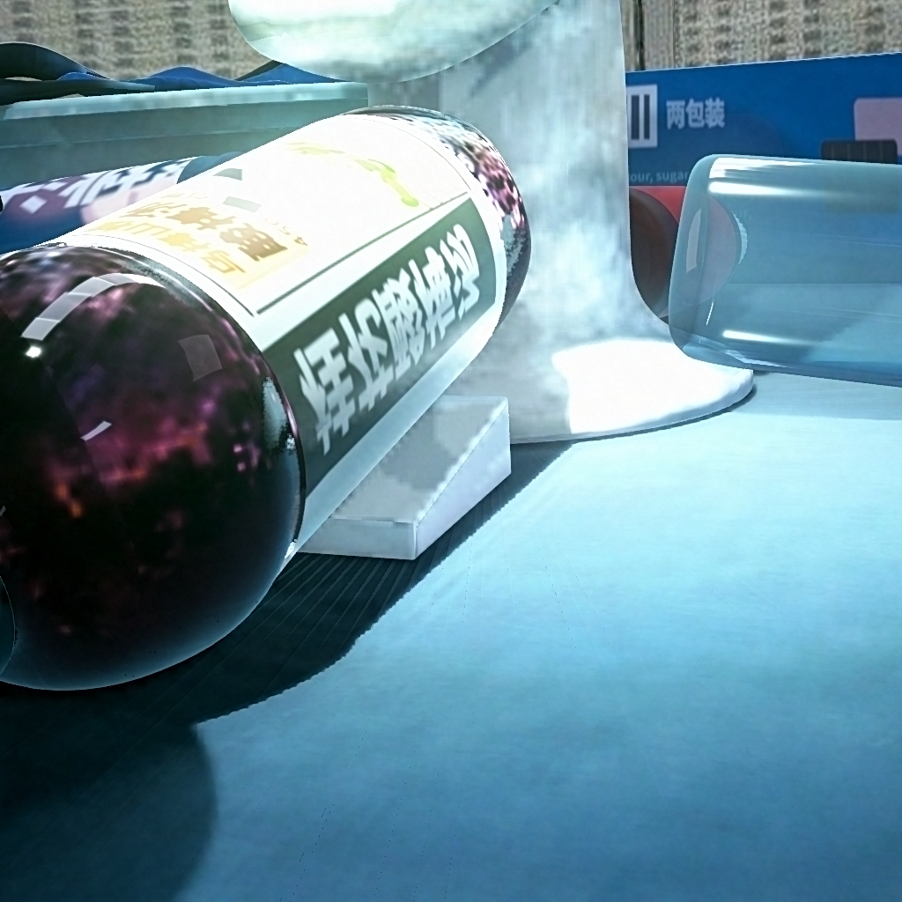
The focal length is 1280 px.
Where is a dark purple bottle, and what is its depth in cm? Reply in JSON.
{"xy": [292, 370], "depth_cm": 19.1}
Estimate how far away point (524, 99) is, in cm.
33.1
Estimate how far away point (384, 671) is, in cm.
19.2
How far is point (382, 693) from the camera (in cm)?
18.4
